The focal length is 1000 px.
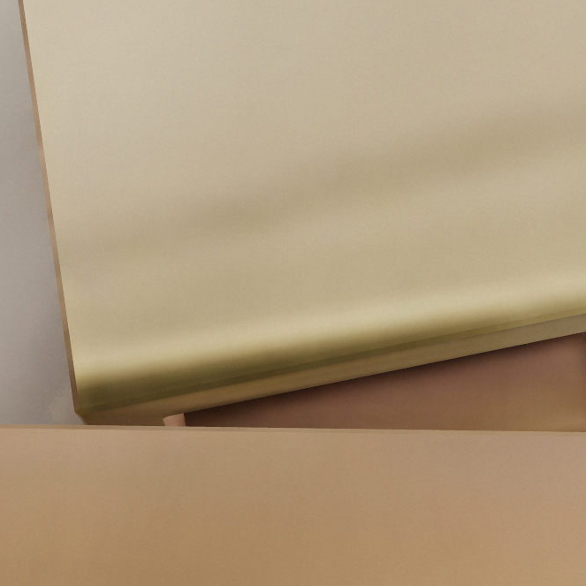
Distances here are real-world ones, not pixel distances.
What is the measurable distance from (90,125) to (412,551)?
5.1cm

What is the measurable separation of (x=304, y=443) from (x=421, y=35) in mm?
45

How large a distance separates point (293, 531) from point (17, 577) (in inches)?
0.94

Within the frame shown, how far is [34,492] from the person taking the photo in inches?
3.42

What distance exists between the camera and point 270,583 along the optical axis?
85 mm

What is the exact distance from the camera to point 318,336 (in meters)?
0.093

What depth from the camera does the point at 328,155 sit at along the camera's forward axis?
0.100 meters

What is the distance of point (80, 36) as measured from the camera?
0.104 m

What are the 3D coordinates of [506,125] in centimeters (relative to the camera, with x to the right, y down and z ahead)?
(2.1, -1.7, 10.2)

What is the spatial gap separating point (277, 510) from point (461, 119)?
43 millimetres

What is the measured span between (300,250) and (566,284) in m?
0.025

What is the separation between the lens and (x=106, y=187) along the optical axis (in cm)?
9.8

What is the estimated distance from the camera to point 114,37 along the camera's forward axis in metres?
0.104

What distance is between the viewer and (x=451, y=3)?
10.7cm

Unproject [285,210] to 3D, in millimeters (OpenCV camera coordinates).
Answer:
(-1, -8, 98)

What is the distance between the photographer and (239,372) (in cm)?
9.2

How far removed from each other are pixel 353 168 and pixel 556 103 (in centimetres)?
2.2

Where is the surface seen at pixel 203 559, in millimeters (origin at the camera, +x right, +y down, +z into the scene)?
(-8, 23, 85)
